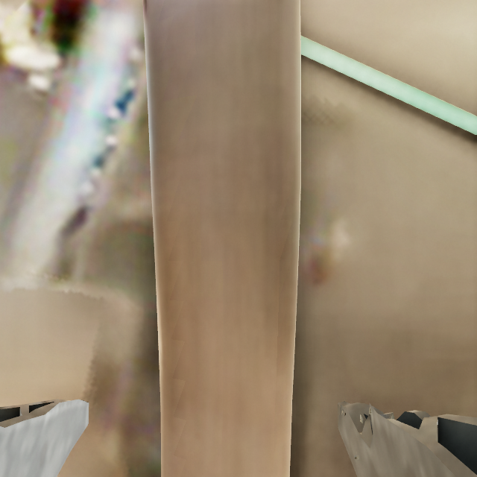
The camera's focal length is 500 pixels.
how much further forward from the jaw tips to the green screwdriver
1.9 centimeters
Where do I need to move, side to side and up and down, to be pointing at the green screwdriver?
1: right by 4.5 centimeters and down by 7.0 centimeters 2: left by 4.5 centimeters and up by 7.0 centimeters 3: right by 4.5 centimeters and up by 7.0 centimeters 4: left by 4.5 centimeters and down by 7.0 centimeters
3
The spot at <439, 106> — how much sideways and how much up or down to line up?
1: right by 5.3 centimeters and down by 6.6 centimeters 2: left by 5.3 centimeters and up by 6.6 centimeters 3: left by 5.3 centimeters and down by 6.6 centimeters 4: right by 5.3 centimeters and up by 6.6 centimeters
4
Tell me how the hand must move, in its own frame, to be at the spot at <391, 83>.
1: left by 4.2 centimeters, down by 7.2 centimeters and forward by 1.9 centimeters 2: right by 4.2 centimeters, down by 7.2 centimeters and forward by 1.9 centimeters 3: right by 4.2 centimeters, up by 7.2 centimeters and forward by 1.9 centimeters 4: left by 4.2 centimeters, up by 7.2 centimeters and forward by 1.9 centimeters
3
